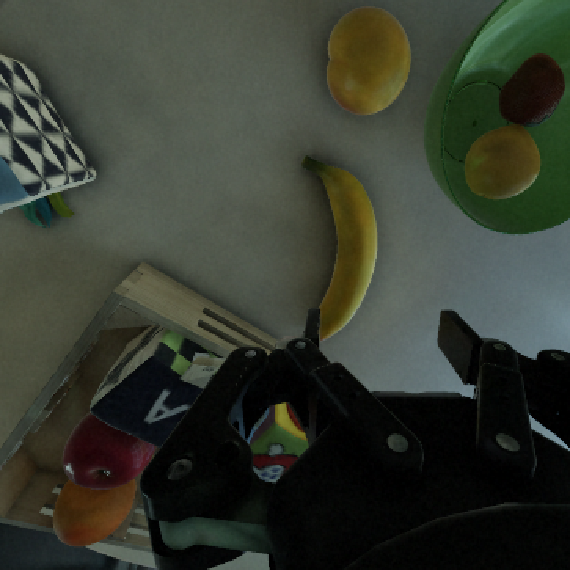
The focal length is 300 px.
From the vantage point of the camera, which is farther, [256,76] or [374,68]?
[256,76]

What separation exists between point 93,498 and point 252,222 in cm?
32.3

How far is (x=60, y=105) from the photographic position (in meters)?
0.238

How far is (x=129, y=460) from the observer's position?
0.305 meters

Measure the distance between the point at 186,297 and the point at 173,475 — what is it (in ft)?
0.758

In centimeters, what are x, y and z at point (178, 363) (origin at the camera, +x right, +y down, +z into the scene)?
(-7.7, 5.9, 25.0)

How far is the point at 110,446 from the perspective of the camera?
0.977ft

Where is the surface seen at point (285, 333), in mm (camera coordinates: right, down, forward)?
(6, 52, 335)

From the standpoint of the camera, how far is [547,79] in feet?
0.593

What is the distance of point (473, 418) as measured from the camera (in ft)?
0.265

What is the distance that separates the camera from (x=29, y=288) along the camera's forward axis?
0.304 meters

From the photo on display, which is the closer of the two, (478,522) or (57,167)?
(478,522)

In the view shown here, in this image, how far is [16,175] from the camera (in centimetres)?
18.4

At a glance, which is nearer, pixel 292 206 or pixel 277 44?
pixel 277 44

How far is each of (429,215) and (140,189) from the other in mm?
261

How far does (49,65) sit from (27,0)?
3.4 centimetres

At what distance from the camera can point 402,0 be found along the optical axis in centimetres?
20.1
